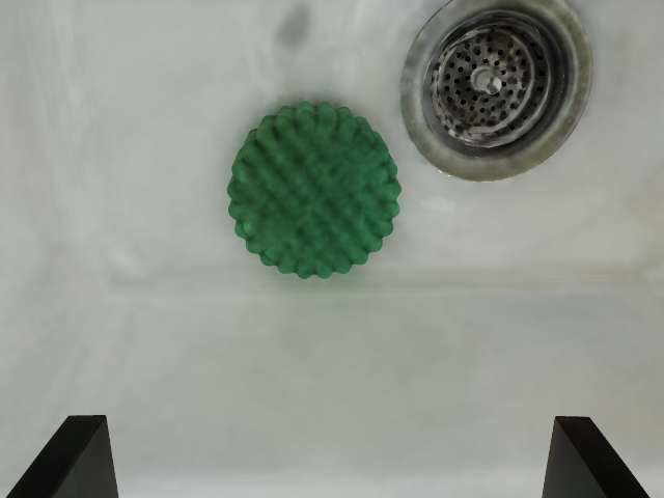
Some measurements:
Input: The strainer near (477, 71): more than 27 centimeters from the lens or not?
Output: yes
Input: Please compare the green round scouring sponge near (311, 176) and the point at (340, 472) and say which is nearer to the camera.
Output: point at (340, 472)
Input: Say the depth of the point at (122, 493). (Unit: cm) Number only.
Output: 22.6
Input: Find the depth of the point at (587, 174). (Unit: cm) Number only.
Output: 34.5
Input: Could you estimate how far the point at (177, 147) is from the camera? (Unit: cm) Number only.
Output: 32.3
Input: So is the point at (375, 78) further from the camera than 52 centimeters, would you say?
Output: no
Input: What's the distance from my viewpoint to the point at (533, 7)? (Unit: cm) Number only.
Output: 30.3
